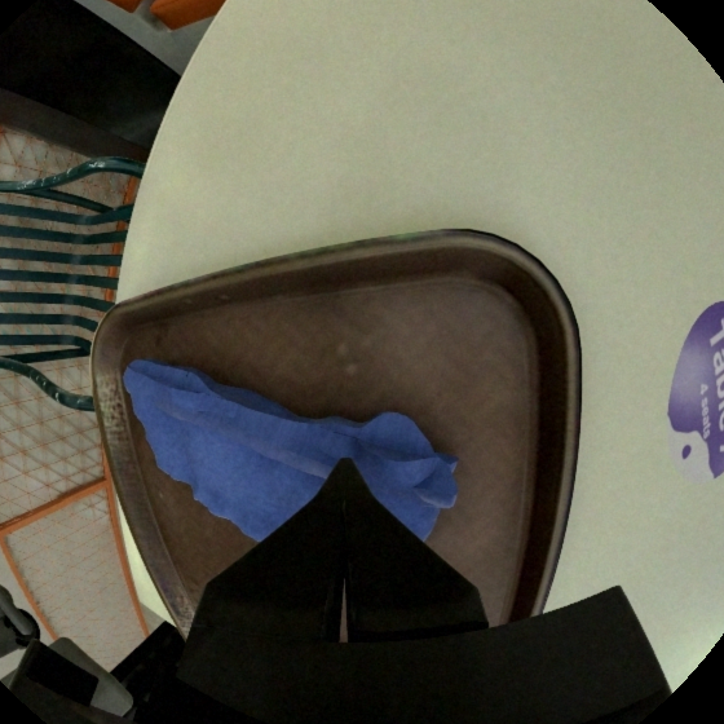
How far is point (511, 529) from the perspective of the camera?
0.510 feet

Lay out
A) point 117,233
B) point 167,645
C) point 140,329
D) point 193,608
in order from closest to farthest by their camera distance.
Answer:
point 140,329, point 193,608, point 167,645, point 117,233

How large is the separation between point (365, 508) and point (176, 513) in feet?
0.723

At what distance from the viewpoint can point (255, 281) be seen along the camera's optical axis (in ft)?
0.497

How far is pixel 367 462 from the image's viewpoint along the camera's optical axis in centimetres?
12.9

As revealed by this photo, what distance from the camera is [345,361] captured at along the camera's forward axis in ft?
0.541

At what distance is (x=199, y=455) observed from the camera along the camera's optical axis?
0.164m

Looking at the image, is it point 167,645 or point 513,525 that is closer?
point 513,525

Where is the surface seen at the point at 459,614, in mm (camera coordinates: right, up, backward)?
(14, -35, -34)

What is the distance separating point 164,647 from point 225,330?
69.4 centimetres

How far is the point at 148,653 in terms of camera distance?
1.158ft

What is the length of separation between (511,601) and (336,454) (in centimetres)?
16.2

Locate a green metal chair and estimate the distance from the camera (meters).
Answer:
(53, 392), 0.460 meters

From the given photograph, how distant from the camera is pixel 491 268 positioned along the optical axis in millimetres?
134

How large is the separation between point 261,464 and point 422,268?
5.00 inches

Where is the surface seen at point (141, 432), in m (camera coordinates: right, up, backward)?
(-0.169, -0.055, -0.206)

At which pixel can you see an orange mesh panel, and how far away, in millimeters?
[60,502], 933 millimeters

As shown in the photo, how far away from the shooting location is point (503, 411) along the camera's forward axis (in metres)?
0.151

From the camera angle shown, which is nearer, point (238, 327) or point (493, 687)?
point (493, 687)
